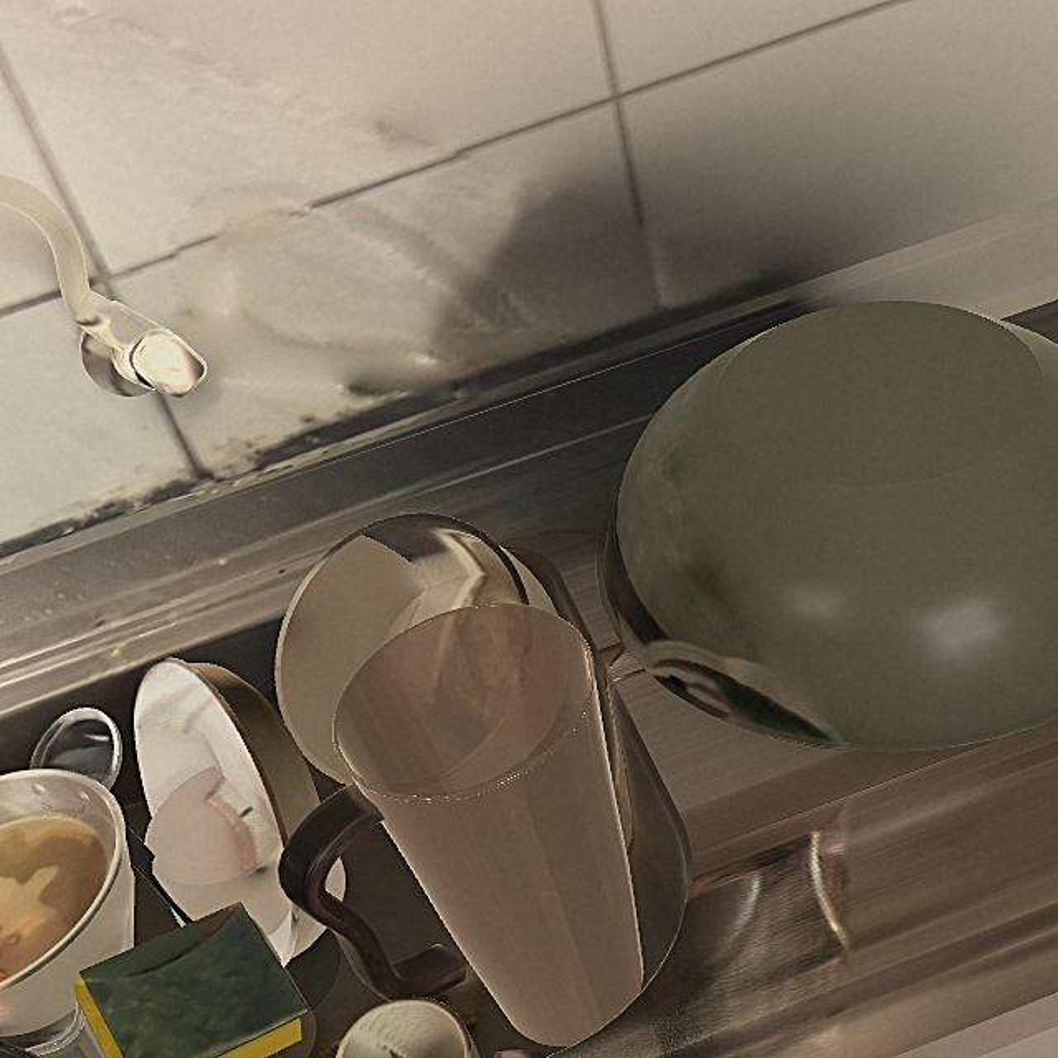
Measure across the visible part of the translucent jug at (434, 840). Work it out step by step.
True size: about 17.6 cm
Edges: (277, 868), (617, 808)
Size in pixels = sqrt((617 - 277)^2 + (868 - 808)^2) = 345 px
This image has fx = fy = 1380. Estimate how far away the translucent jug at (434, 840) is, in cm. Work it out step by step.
Depth = focal length * true size / size in pixels = 1380 * 17.6 / 345 = 70.4 cm
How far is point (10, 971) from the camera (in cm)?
75.8
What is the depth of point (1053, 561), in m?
0.744
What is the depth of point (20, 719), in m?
0.932
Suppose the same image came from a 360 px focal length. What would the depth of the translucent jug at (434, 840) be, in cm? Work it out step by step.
Depth = focal length * true size / size in pixels = 360 * 17.6 / 345 = 18.4 cm
